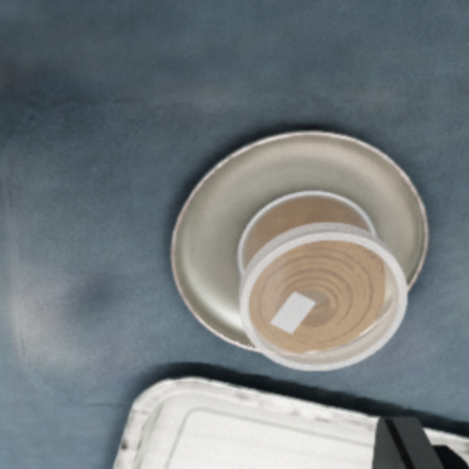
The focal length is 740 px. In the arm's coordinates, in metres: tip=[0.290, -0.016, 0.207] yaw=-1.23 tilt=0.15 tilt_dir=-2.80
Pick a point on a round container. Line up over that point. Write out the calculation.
Round container: at (312, 264)
Going straight down, the gripper lands at: (169, 85)
Error right in the picture ≈ 0.068 m
Error up in the picture ≈ -0.071 m
Picture right, in the arm's axes = (cos(yaw), sin(yaw)) = (cos(-1.23), sin(-1.23)) = (0.334, -0.942)
Picture up, in the arm's axes = (-sin(yaw), cos(yaw)) = (0.942, 0.334)
Move = error right · picture right + error up · picture up = 0.068 · (0.334, -0.942) + (-0.071) · (0.942, 0.334) = (-0.044, -0.088) m
Goal = tip + move = (0.290, -0.016) + (-0.044, -0.088) = (0.246, -0.104) m
Distance to move = √((-0.044)² + (-0.088)²) = 0.098 m
Lined up before moving (within 0.02 m)? 0.098 ≥ 0.02, so no
